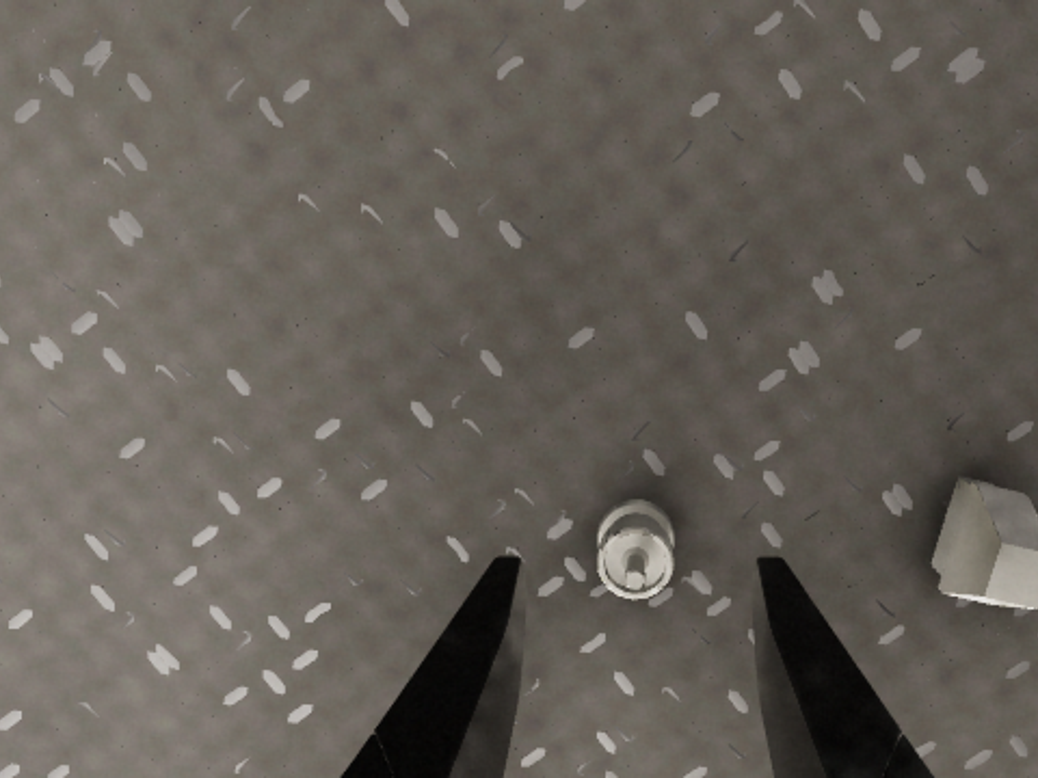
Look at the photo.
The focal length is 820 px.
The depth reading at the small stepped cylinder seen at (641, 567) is fourteen centimetres.
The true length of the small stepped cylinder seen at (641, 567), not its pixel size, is two centimetres.
